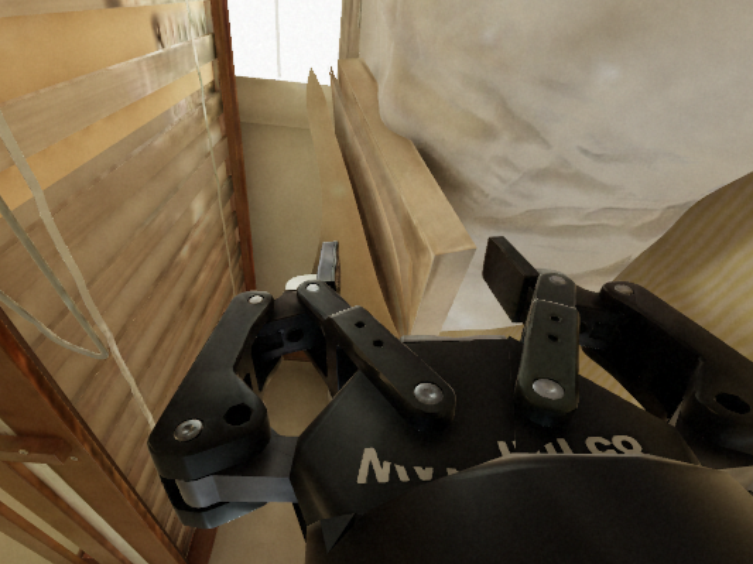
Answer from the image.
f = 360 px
the surface at column 464, row 171 approach depth from the gripper tips: 4.0 centimeters.
the surface at column 540, row 79 approach depth from the gripper tips: 0.7 centimeters.
the surface at column 478, row 178 approach depth from the gripper tips: 3.5 centimeters.
TCP lateral offset to the surface at column 464, row 171: 3.4 centimeters to the right.
horizontal and vertical end effector correction for the surface at column 540, row 79: 4.9 centimeters to the right, then 7.3 centimeters up.
lateral gap from the jaws to the surface at column 478, row 178: 4.1 centimeters to the right.
gripper-frame vertical shift to the surface at column 464, row 171: 2.8 centimeters up.
